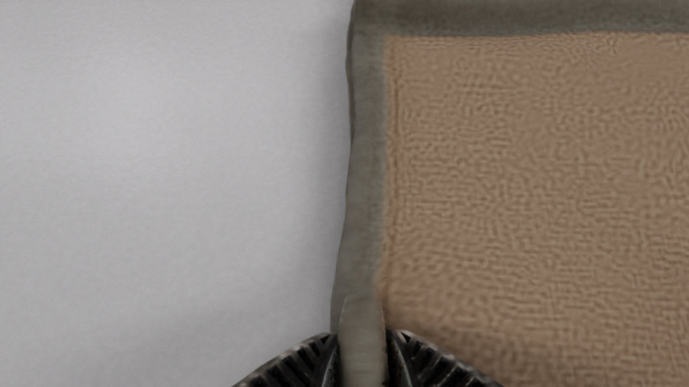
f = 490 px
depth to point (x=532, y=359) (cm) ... 11.3
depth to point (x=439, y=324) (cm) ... 11.0
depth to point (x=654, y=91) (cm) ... 14.7
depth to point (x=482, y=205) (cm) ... 13.0
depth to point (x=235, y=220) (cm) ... 15.7
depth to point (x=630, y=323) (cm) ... 11.9
